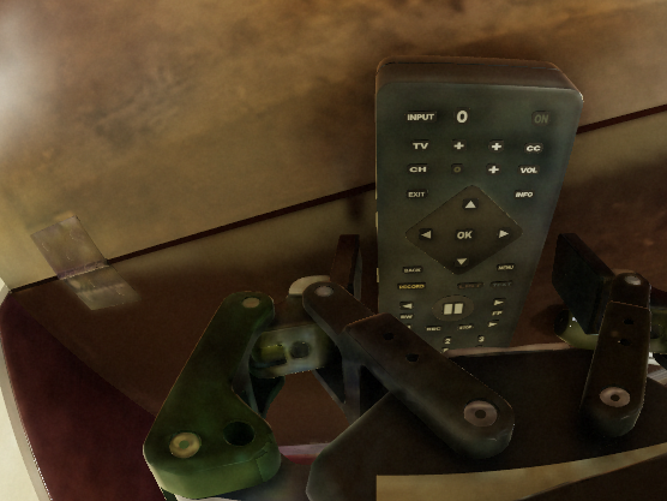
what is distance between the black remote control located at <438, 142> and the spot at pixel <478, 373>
around 2 in
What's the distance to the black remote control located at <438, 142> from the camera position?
around 4 in
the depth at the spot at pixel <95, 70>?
around 6 in
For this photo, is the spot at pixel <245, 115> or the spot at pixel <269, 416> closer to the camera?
the spot at pixel <245, 115>
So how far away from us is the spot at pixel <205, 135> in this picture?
around 6 in
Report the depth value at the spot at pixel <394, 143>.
around 4 in
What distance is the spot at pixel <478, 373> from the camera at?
around 3 in
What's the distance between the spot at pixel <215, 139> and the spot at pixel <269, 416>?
around 8 in
